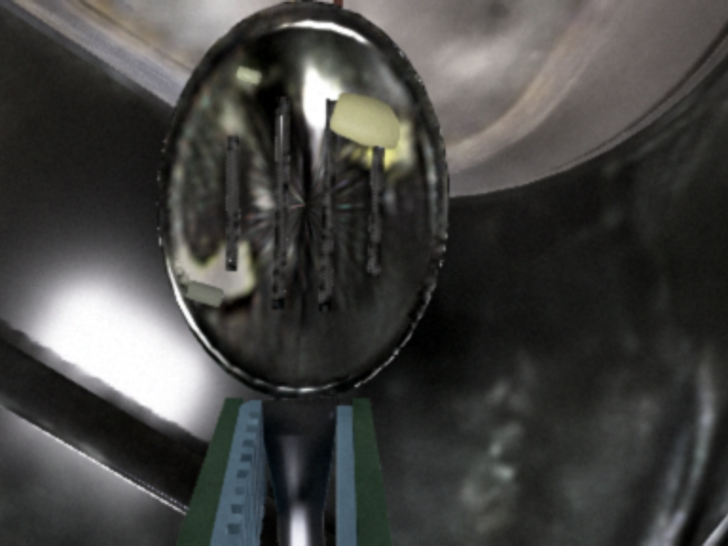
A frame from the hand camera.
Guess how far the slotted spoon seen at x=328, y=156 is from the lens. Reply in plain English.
134 millimeters or so.
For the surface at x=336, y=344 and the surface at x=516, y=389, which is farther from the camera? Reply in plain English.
It's the surface at x=516, y=389.
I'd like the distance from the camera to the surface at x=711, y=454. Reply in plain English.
Around 186 millimeters.
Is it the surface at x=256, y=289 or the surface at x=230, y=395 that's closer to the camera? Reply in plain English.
The surface at x=256, y=289 is closest.
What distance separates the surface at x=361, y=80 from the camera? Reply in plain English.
Close to 130 millimeters.
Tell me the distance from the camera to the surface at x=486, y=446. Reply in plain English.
Depth: 182 millimeters.
